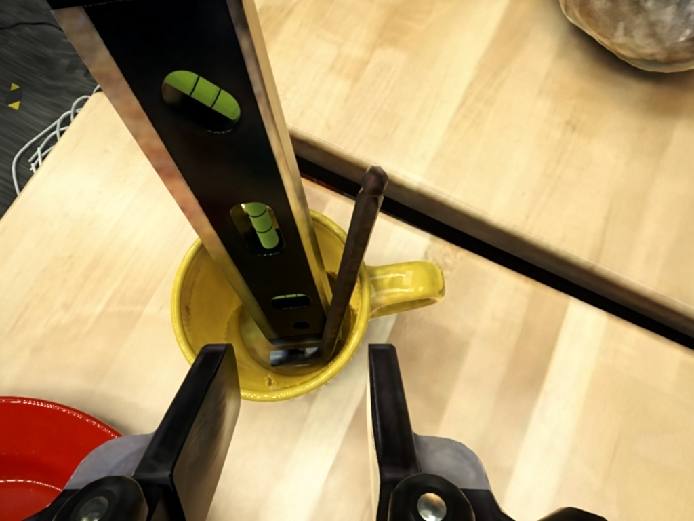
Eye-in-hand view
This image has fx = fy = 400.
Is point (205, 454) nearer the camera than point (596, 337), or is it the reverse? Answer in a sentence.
That's point (205, 454).
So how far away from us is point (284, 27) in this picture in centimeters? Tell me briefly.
32.5 cm, roughly.
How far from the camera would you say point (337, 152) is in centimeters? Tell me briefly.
Looks like 30.1 cm.
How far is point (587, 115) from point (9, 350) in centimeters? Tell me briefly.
Close to 44.7 cm.
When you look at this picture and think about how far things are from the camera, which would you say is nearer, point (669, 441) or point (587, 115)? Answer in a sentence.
It's point (669, 441).
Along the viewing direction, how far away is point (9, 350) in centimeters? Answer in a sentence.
It's 26.2 cm away.
